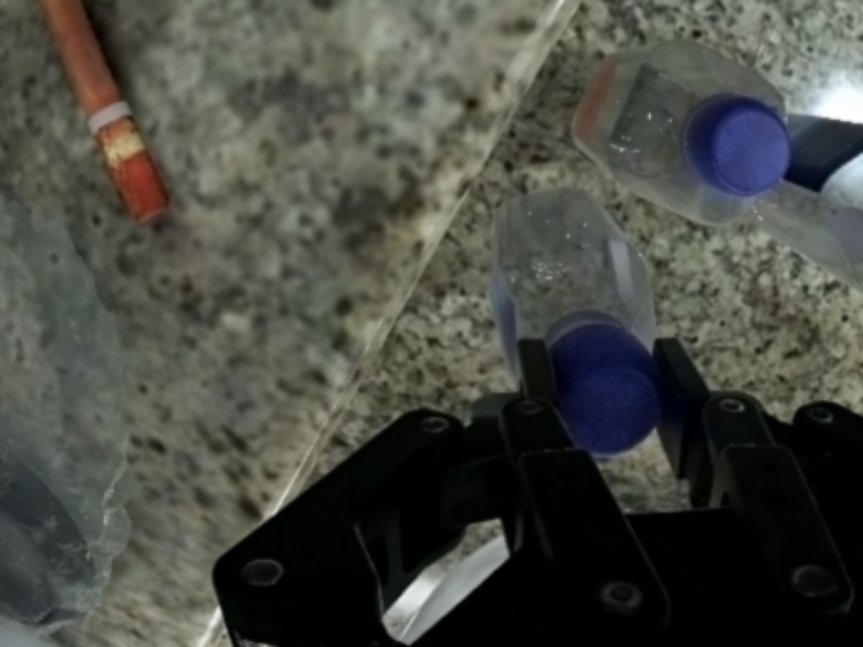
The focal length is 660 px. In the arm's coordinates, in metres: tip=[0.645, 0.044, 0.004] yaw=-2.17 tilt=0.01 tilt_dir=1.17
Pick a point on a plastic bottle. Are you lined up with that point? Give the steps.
Plastic bottle: pixel (640, 122)
Where the gripper would land: (573, 303)
Error right in the image: about 0.022 m
Error up in the image: about 0.061 m
Image right, in the arm's axes = (cos(yaw), sin(yaw)) = (cos(-2.17), sin(-2.17)) = (-0.564, -0.826)
Image up, in the arm's axes = (-sin(yaw), cos(yaw)) = (0.826, -0.564)
Move = error right * image right + error up * image up = 0.022 * (-0.564, -0.826) + 0.061 * (0.826, -0.564) = (0.038, -0.053) m
Target = tip + move = (0.645, 0.044) + (0.038, -0.053) = (0.683, -0.009) m
Distance to move = sqrt(0.038^2 + (-0.053)^2) = 0.065 m
Lined up (within 0.02 m)? 0.065 >= 0.02, so no
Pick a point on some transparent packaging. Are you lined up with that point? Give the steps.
Transparent packaging: pixel (8, 304)
Where the gripper would land: (573, 303)
Error right in the image: about -0.239 m
Error up in the image: about -0.005 m
Image right, in the arm's axes = (cos(yaw), sin(yaw)) = (cos(-2.17), sin(-2.17)) = (-0.564, -0.826)
Image up, in the arm's axes = (-sin(yaw), cos(yaw)) = (0.826, -0.564)
Move = error right * image right + error up * image up = -0.239 * (-0.564, -0.826) + (-0.005) * (0.826, -0.564) = (0.131, 0.200) m
Target = tip + move = (0.645, 0.044) + (0.131, 0.200) = (0.776, 0.244) m
Distance to move = sqrt(0.131^2 + 0.200^2) = 0.239 m
Lined up (within 0.02 m)? 0.239 >= 0.02, so no
